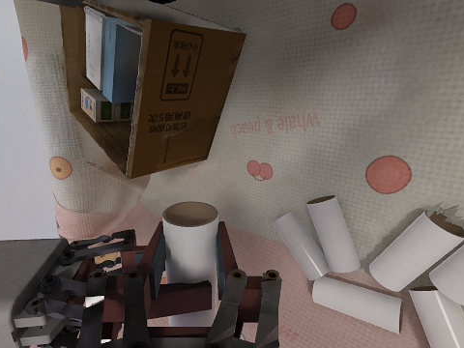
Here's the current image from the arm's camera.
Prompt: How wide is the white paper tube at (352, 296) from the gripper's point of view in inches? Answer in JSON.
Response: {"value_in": 1.6}

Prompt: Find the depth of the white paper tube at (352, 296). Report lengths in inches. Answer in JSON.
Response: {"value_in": 13.1}

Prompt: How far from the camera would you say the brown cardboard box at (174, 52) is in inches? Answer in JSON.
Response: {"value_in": 13.3}

